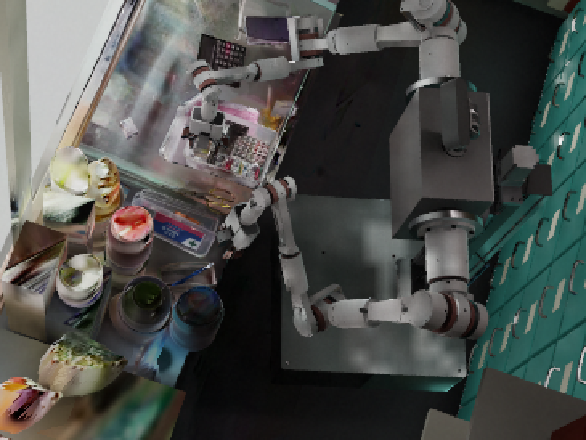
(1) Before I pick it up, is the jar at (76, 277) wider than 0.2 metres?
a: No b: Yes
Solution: a
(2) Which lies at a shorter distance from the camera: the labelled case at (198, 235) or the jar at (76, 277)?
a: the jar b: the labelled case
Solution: a
